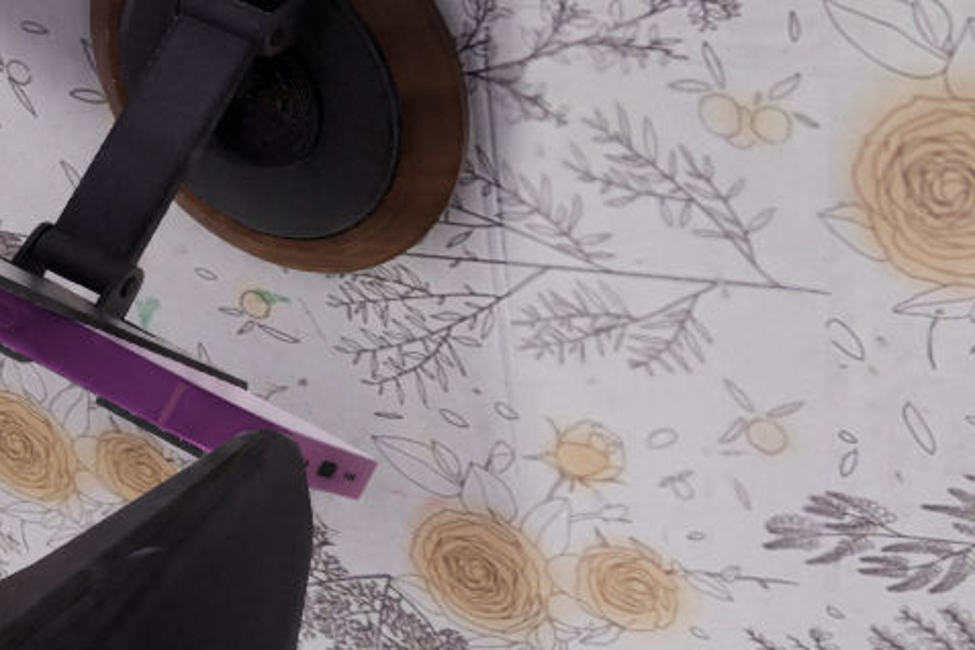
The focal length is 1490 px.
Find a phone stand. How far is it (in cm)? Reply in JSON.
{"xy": [309, 11], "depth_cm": 30.8}
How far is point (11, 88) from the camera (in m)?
0.36
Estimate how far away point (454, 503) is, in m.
0.37
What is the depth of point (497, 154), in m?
0.32
